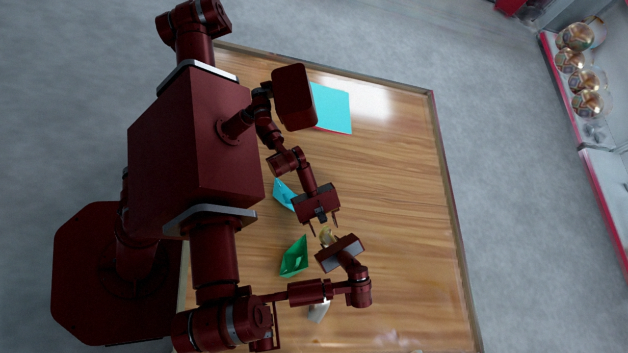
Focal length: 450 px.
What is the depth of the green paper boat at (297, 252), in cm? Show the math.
True size ≈ 13.5 cm
Edges: (292, 275), (301, 237)
Size in pixels = √((301 − 292)² + (275 − 237)²) = 39 px
Distance from the camera = focal length × true size / size in pixels = 450 × 13.5 / 39 = 155.8 cm
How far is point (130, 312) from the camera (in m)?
1.699
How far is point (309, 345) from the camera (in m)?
1.468
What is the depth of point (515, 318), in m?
2.656
